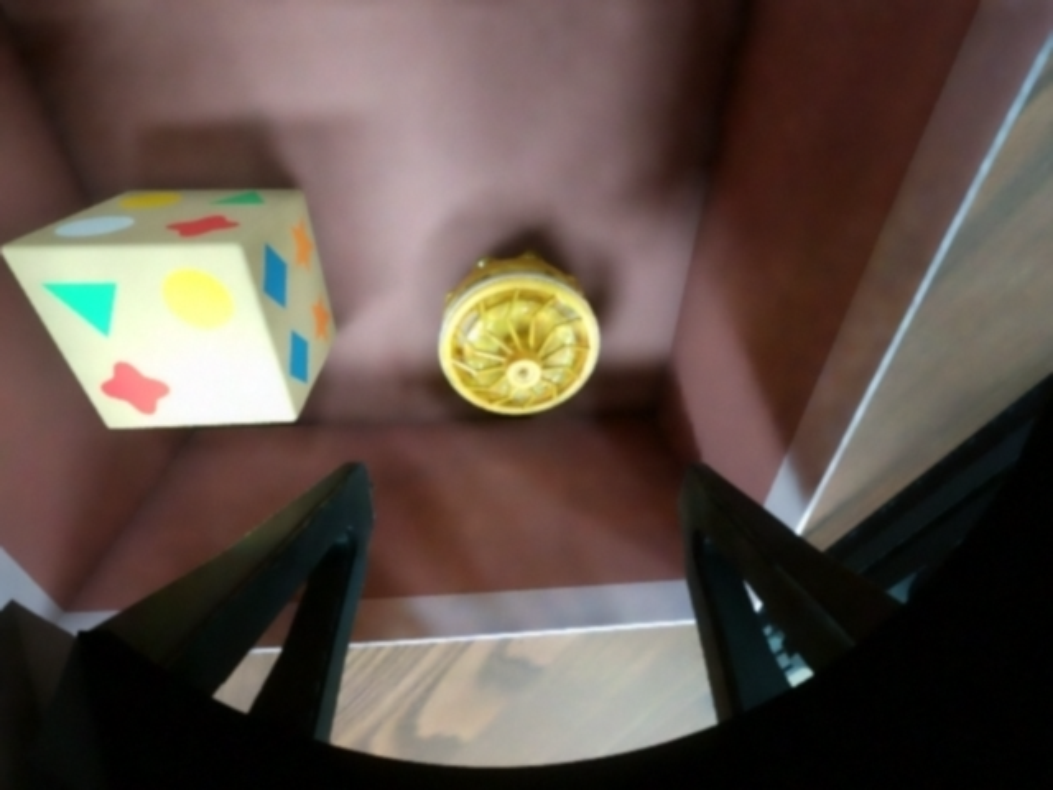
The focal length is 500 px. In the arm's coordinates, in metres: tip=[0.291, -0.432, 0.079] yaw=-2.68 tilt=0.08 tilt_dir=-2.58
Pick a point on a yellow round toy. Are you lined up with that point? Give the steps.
Yellow round toy: pixel (510, 349)
Spot straight below the gripper: (510, 367)
Gap right in the picture ≈ 0.000 m
Gap up in the picture ≈ 0.003 m
Picture right, in the arm's axes = (cos(yaw), sin(yaw)) = (cos(-2.68), sin(-2.68)) = (-0.895, -0.445)
Picture up, in the arm's axes = (-sin(yaw), cos(yaw)) = (0.445, -0.895)
Move = gap right * picture right + gap up * picture up = 0.000 * (-0.895, -0.445) + 0.003 * (0.445, -0.895) = (0.001, -0.003) m
Goal = tip + move = (0.291, -0.432) + (0.001, -0.003) = (0.292, -0.435) m
Distance to move = sqrt(0.001^2 + (-0.003)^2) = 0.003 m
Lined up (within 0.02 m)? 0.003 < 0.02, so yes
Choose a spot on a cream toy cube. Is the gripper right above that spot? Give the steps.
Cream toy cube: pixel (222, 313)
Spot straight below the gripper: (510, 367)
Gap right in the picture ≈ -0.068 m
Gap up in the picture ≈ 0.027 m
Picture right, in the arm's axes = (cos(yaw), sin(yaw)) = (cos(-2.68), sin(-2.68)) = (-0.895, -0.445)
Picture up, in the arm's axes = (-sin(yaw), cos(yaw)) = (0.445, -0.895)
Move = gap right * picture right + gap up * picture up = -0.068 * (-0.895, -0.445) + 0.027 * (0.445, -0.895) = (0.073, 0.006) m
Goal = tip + move = (0.291, -0.432) + (0.073, 0.006) = (0.364, -0.426) m
Distance to move = sqrt(0.073^2 + 0.006^2) = 0.073 m
Lined up (within 0.02 m)? 0.073 >= 0.02, so no
